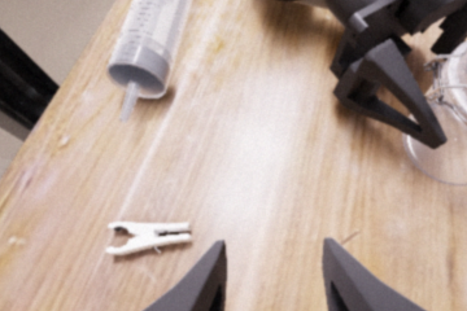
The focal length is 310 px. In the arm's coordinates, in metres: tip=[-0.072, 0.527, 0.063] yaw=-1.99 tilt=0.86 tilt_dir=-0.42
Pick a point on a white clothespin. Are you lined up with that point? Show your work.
White clothespin: pixel (143, 232)
Where the gripper would land, going straight down: (272, 271)
Offset right in the image ≈ -0.091 m
Offset up in the image ≈ 0.026 m
Image right, in the arm's axes = (cos(yaw), sin(yaw)) = (cos(-1.99), sin(-1.99)) = (-0.407, -0.913)
Image up, in the arm's axes = (-sin(yaw), cos(yaw)) = (0.913, -0.407)
Move = offset right × image right + offset up × image up = -0.091 × (-0.407, -0.913) + 0.026 × (0.913, -0.407) = (0.061, 0.073) m
Goal = tip + move = (-0.072, 0.527) + (0.061, 0.073) = (-0.011, 0.600) m
Length of the move = √(0.061² + 0.073²) = 0.095 m
Lined up (within 0.02 m)? 0.095 ≥ 0.02, so no
